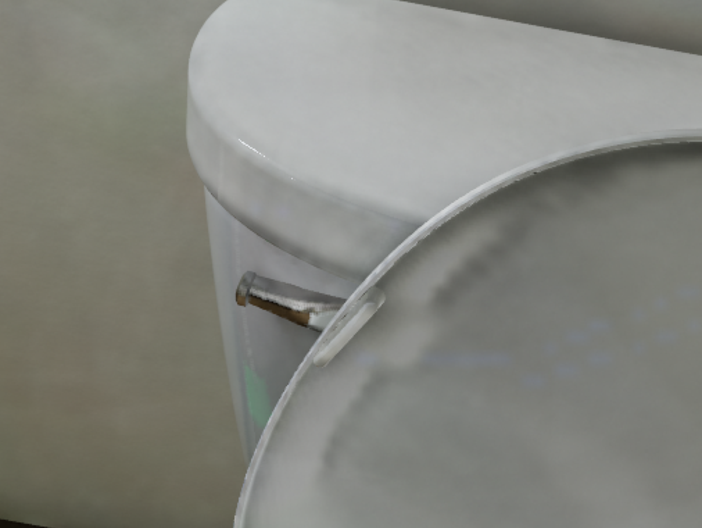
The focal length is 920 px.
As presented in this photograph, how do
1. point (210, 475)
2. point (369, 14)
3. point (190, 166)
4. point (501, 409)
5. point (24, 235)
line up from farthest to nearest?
1. point (210, 475)
2. point (24, 235)
3. point (190, 166)
4. point (369, 14)
5. point (501, 409)

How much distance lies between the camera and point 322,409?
1.361 ft

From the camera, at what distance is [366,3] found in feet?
1.659

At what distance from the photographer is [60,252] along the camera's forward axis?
74.1cm

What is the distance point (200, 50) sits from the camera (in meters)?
0.451

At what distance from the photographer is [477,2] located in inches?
21.77

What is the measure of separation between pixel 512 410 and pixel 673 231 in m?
0.108

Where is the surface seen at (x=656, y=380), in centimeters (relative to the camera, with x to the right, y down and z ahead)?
(12.9, 4.9, 38.7)

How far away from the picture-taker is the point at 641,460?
412 millimetres

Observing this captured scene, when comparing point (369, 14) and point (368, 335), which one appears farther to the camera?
point (369, 14)

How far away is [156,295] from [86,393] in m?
0.159

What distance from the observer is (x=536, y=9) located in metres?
0.551

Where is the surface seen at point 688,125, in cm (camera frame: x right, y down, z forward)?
(16.4, -6.7, 44.4)

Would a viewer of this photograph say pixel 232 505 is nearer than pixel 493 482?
No

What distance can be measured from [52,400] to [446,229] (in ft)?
2.024

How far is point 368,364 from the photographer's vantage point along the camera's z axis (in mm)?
398

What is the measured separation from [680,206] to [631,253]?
0.086 feet
